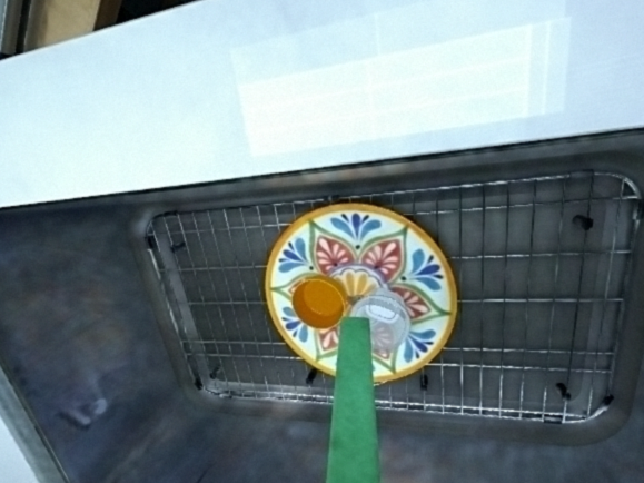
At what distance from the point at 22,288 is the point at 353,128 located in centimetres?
44.7

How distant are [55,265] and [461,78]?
50.1 cm

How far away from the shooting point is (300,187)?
416 mm

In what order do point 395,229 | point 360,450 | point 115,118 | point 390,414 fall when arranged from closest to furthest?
point 360,450, point 115,118, point 395,229, point 390,414

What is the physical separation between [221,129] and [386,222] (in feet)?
0.76

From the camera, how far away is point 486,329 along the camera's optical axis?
16.06 inches

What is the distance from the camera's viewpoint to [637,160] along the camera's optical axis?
0.950 feet

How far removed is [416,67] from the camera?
0.488ft

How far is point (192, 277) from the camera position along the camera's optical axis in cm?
54.2

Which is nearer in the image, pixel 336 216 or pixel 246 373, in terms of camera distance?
pixel 336 216

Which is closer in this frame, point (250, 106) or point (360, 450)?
point (360, 450)

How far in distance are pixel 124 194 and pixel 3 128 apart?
8.1cm

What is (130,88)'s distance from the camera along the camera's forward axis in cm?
20.1

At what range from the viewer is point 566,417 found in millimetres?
393

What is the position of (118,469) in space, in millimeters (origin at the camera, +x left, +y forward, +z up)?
(293, 457, -335)

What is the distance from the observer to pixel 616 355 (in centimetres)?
34.8

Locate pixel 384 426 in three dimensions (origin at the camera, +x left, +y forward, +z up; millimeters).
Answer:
(-102, 462, -296)
